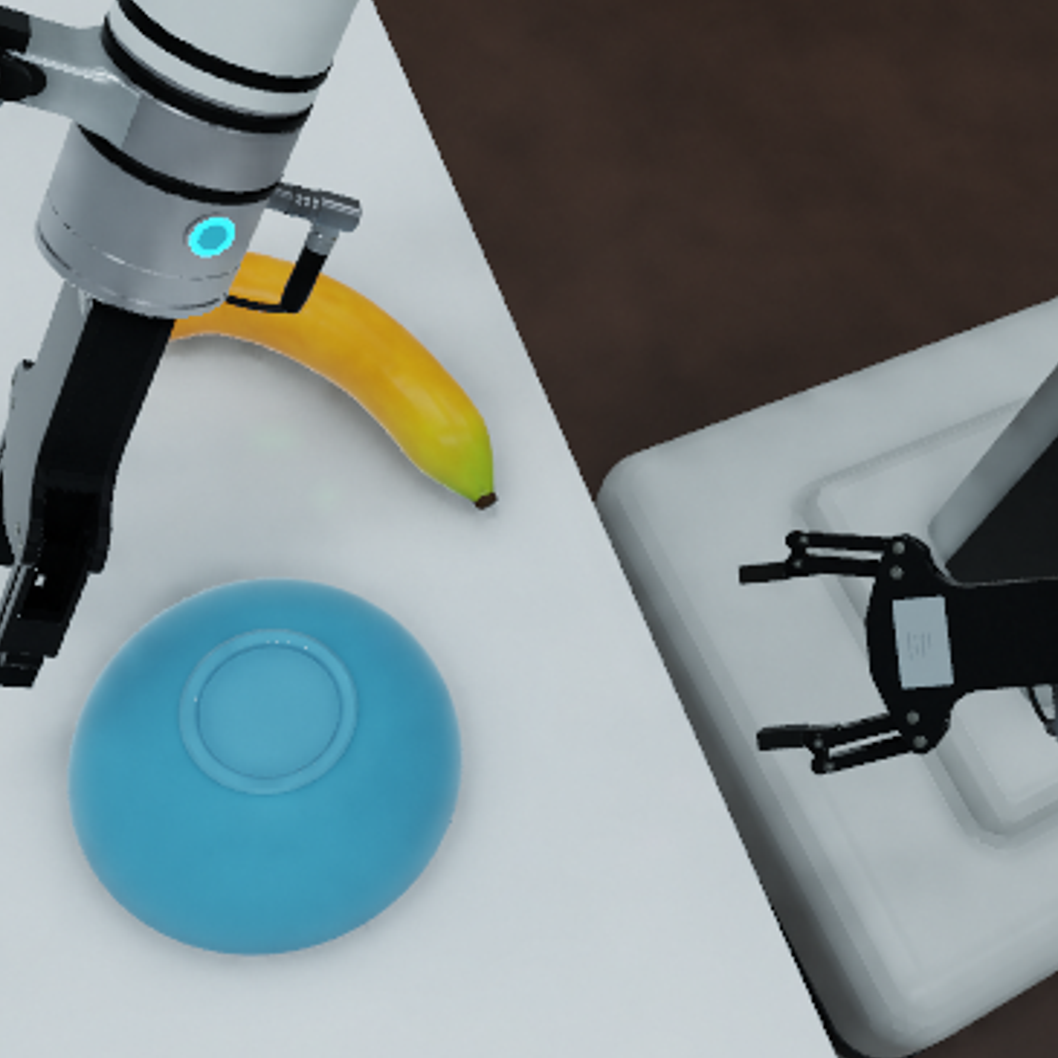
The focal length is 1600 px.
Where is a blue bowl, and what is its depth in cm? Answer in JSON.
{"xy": [302, 757], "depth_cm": 56.7}
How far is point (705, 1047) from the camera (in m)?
0.62
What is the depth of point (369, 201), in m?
0.76
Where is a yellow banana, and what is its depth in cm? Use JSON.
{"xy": [453, 430], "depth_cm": 67.5}
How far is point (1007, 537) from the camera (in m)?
1.13
